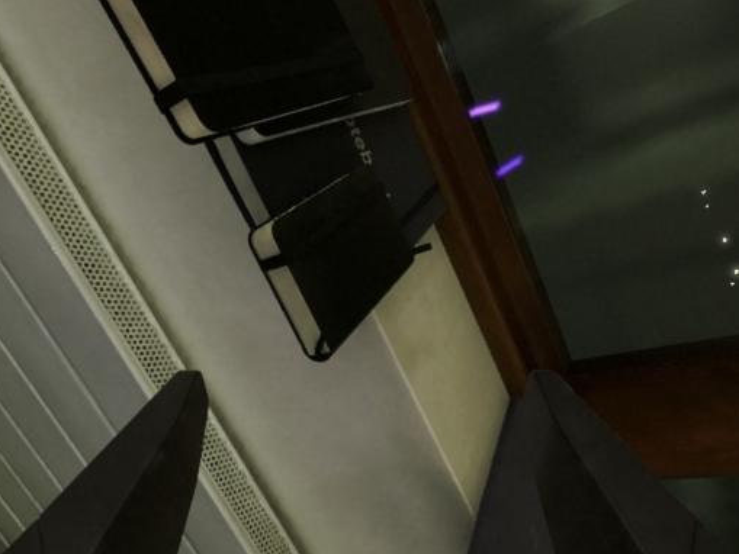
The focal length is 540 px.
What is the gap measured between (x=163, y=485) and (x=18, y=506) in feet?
2.185

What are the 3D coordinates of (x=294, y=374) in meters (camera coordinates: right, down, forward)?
(-0.056, 0.072, 0.398)

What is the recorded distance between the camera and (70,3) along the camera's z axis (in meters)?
0.334

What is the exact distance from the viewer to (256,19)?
0.238 m

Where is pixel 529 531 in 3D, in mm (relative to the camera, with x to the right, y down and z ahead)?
(125, 201, 428)

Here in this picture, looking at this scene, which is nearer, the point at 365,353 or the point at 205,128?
the point at 205,128

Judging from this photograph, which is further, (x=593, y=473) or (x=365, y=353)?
(x=365, y=353)

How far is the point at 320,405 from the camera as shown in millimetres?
401

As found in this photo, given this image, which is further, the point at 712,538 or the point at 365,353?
the point at 365,353

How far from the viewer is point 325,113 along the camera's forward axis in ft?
0.962

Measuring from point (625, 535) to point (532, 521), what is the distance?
412 mm

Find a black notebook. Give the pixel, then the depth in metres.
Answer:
(357,263), 0.277 metres

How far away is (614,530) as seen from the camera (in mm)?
74

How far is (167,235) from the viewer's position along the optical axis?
1.276 ft

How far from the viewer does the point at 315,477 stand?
0.440m

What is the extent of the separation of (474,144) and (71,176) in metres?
0.323

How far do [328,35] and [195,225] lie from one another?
162 mm

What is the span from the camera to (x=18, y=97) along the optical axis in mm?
373
